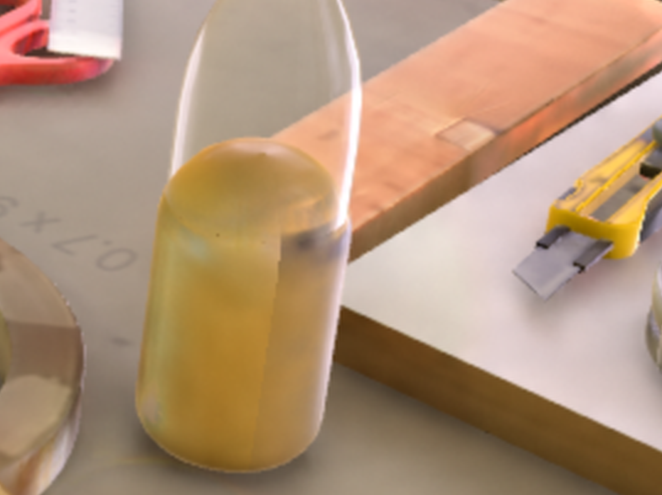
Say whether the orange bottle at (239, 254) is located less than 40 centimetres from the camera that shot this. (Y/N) N
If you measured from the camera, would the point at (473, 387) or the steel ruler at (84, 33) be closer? point at (473, 387)
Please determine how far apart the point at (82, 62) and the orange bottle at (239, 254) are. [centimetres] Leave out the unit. 28.1
